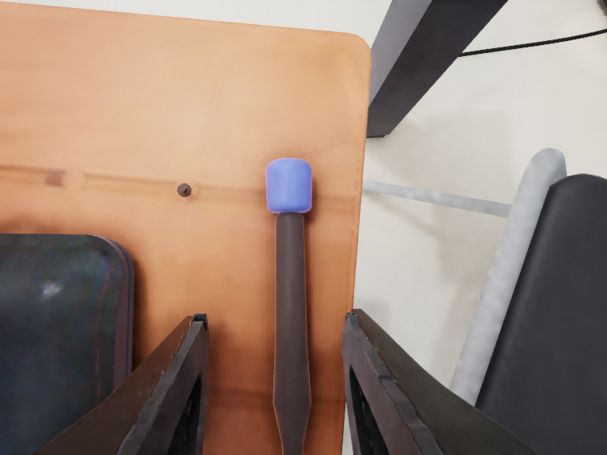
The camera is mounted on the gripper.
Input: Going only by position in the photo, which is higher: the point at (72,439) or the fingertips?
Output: the fingertips
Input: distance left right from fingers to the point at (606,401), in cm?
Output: right 17.0
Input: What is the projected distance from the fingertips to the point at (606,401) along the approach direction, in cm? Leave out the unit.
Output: 4.4
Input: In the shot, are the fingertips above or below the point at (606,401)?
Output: above
